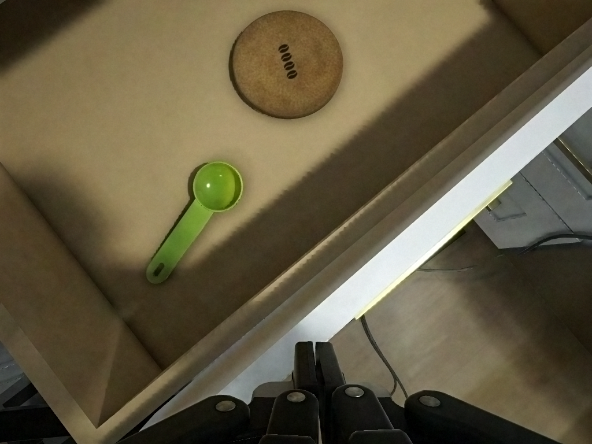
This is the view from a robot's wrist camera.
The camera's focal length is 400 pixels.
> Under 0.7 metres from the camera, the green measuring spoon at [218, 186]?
Yes.
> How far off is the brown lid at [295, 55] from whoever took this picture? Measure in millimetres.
Approximately 348 millimetres.
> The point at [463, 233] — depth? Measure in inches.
Approximately 42.6 inches.
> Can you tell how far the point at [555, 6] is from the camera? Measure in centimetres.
Approximately 32.6 centimetres.
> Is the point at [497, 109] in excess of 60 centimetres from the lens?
No.
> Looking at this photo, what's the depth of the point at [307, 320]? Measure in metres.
Approximately 0.183 metres.
